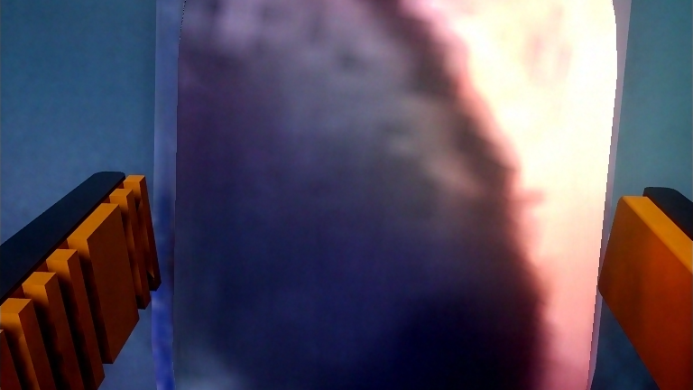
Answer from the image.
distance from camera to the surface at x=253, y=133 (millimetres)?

60

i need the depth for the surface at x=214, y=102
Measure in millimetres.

61

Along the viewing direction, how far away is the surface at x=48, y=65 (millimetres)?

109

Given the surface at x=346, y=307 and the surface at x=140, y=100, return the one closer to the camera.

surface at x=346, y=307

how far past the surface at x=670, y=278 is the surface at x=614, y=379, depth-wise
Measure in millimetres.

51

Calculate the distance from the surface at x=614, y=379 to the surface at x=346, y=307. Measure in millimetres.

74

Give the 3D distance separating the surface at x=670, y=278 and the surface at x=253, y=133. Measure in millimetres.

46

